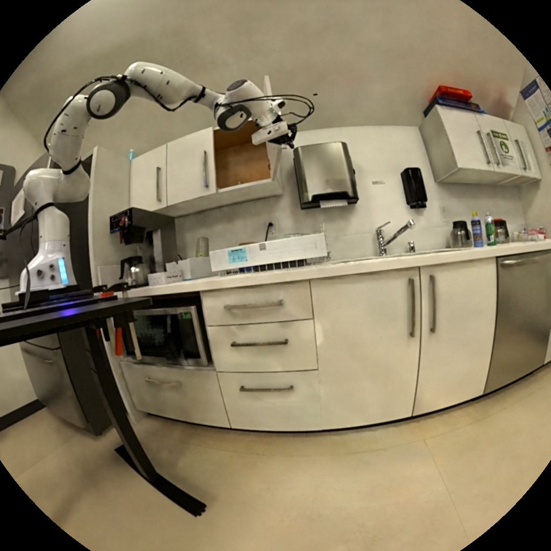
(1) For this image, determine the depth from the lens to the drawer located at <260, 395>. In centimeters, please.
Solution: 93.4 centimeters
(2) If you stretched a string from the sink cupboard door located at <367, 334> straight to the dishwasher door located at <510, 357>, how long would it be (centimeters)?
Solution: 91.6 centimeters
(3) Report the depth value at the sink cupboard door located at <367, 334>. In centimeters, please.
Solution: 83.6 centimeters
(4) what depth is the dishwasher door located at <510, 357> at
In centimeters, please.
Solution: 68.7 centimeters
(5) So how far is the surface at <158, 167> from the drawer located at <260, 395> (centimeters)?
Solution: 143.6 centimeters
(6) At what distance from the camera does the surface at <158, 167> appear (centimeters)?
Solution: 122.1 centimeters
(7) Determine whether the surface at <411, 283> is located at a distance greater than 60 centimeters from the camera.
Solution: yes
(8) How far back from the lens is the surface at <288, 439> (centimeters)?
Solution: 96.5 centimeters
